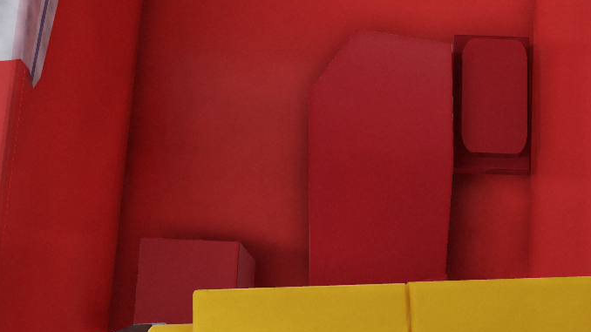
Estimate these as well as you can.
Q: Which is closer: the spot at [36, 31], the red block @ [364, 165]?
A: The spot at [36, 31]
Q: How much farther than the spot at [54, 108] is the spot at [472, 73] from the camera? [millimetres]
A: ~37 mm
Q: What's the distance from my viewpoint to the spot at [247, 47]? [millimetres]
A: ~234 mm
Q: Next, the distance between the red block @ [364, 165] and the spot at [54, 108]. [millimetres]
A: ~65 mm
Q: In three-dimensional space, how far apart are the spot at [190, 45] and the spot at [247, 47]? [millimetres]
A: ~13 mm
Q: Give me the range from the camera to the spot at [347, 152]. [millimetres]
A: ~210 mm
